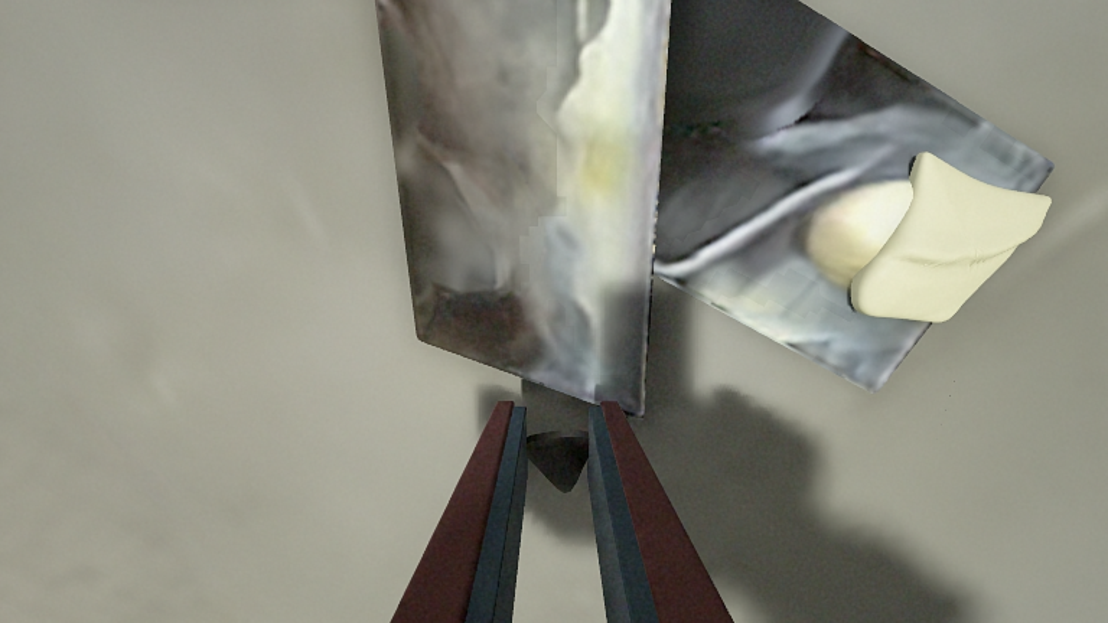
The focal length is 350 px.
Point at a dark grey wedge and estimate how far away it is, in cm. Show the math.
Location: (561, 454)
Edges: (532, 461), (585, 461)
Apparent size = 585 - 532 = 53 px
Physical size ~ 1.3 cm
Distance from the camera = focal length * physical size / apparent size = 350 * 1.3 / 53 = 8.6 cm
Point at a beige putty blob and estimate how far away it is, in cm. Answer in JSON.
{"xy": [970, 214], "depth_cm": 8.7}
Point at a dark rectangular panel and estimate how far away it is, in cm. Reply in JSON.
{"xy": [797, 143], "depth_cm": 9.1}
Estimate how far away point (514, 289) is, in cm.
9.9
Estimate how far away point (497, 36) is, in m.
0.084
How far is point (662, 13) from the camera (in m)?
0.082
